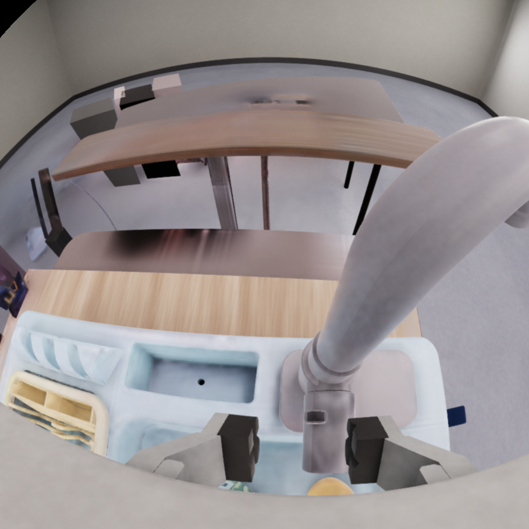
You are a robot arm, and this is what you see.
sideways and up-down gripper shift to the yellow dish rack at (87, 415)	187 millimetres to the left, 60 millimetres down
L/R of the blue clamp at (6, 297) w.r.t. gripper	left
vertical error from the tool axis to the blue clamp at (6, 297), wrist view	37 millimetres up
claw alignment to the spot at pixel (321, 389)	8 millimetres to the right, 6 millimetres up
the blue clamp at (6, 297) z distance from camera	224 millimetres
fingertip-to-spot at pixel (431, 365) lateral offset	93 millimetres to the right
